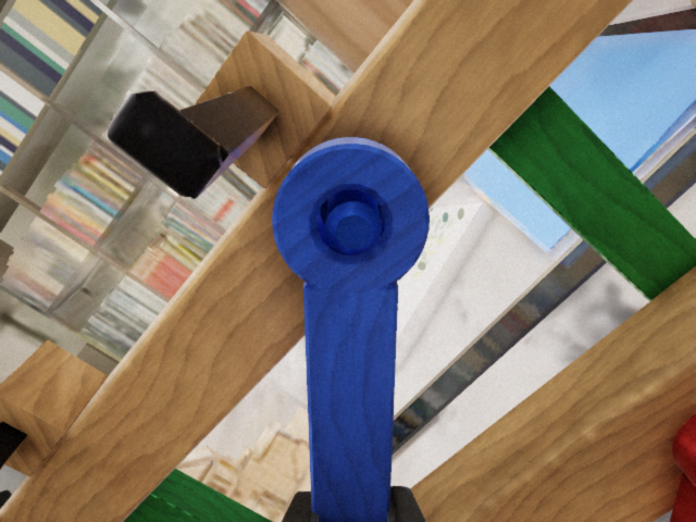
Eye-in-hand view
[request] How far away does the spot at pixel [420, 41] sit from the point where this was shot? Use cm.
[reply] 7.1 cm
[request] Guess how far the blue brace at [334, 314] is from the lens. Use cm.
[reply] 7.0 cm
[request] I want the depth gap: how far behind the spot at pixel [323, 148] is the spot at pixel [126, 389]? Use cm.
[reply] 3.6 cm
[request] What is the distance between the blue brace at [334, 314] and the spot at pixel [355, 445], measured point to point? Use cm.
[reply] 2.4 cm
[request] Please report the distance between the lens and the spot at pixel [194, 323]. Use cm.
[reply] 9.1 cm
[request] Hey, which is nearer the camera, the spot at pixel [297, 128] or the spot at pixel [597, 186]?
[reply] the spot at pixel [297, 128]
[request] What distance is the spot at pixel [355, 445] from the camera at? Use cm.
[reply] 7.8 cm
